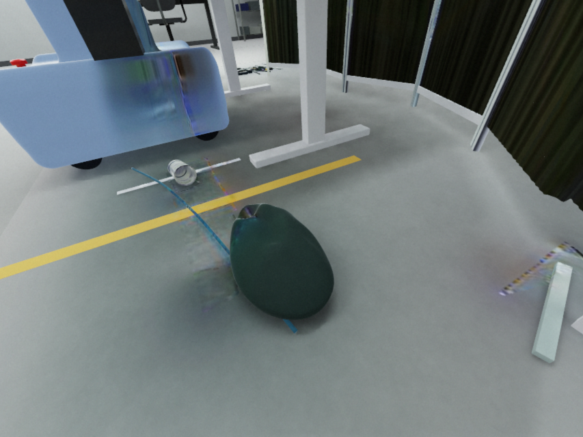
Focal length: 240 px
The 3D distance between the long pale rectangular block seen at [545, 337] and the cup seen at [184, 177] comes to 0.99 metres.
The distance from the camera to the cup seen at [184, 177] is 0.86 metres.
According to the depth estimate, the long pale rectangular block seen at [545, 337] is 0.37 metres from the camera.
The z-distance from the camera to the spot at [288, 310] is 0.40 metres.
